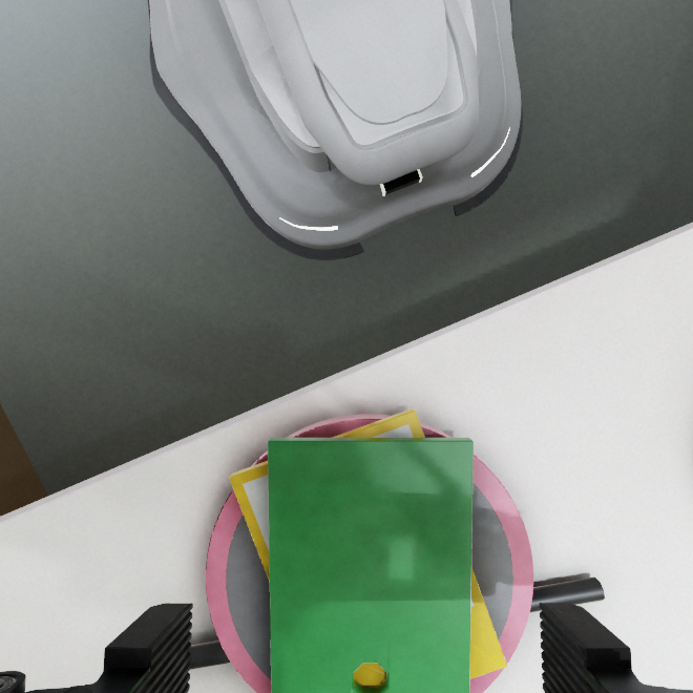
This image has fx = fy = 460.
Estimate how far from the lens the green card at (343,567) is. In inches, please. 4.8 in
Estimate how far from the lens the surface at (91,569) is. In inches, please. 5.5 in
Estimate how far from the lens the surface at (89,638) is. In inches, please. 5.6 in
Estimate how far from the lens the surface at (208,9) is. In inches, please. 29.5 in
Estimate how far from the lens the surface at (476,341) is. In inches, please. 5.3 in
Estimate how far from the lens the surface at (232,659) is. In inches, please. 5.2 in
